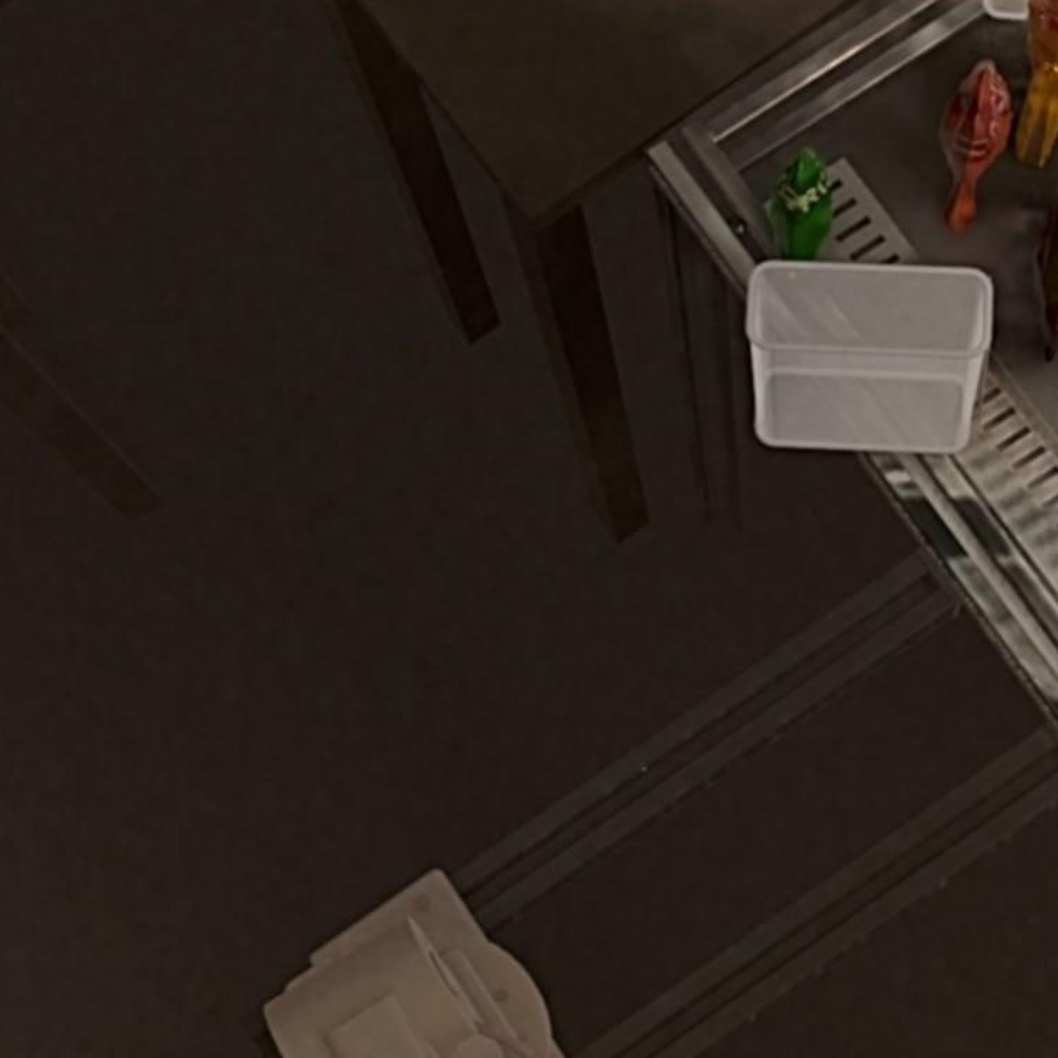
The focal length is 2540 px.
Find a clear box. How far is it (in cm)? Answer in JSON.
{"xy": [910, 367], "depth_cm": 103.7}
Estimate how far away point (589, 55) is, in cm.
122.7
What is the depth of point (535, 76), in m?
1.227
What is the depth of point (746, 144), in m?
1.208
